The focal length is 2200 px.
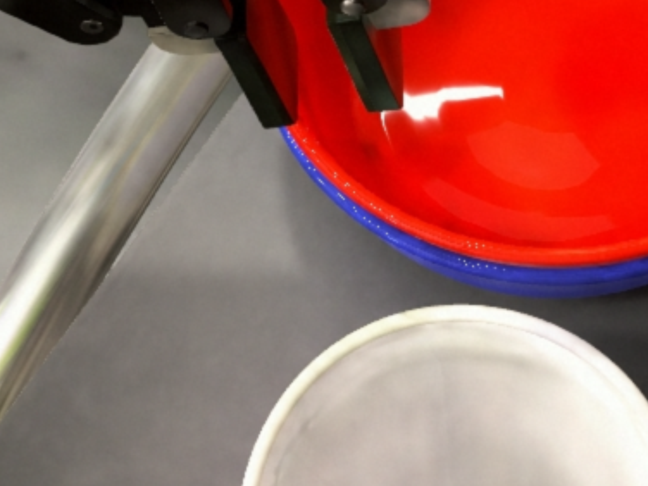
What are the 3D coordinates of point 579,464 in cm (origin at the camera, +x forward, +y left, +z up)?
(42.7, -5.0, -4.3)

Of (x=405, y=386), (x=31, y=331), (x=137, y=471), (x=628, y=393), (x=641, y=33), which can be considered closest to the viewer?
(x=628, y=393)

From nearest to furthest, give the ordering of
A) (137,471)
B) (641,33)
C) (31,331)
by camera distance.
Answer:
(137,471) < (641,33) < (31,331)

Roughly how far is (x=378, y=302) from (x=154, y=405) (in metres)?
0.059

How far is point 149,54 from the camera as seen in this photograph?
26.30 inches

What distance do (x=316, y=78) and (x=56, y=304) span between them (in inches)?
5.43

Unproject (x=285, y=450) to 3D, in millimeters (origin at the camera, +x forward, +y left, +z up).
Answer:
(400, 7, -38)

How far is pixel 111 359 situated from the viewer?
53.0cm

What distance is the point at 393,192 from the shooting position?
1.750ft

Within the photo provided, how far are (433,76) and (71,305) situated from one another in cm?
15.0

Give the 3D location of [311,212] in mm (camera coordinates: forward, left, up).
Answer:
(544, 3, 7)

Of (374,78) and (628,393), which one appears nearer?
(628,393)

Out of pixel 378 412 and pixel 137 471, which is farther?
pixel 137 471

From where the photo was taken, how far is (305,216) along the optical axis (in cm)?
54.4

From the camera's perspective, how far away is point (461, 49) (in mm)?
551

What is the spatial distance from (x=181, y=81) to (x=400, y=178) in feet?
0.477

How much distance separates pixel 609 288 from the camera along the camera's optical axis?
0.498m

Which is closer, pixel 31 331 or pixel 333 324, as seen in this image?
pixel 333 324

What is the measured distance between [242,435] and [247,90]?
123mm

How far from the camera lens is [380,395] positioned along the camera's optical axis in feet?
1.362

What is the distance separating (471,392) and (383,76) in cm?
6.2

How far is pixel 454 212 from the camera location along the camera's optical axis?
1.741ft

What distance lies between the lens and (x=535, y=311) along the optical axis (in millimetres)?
527
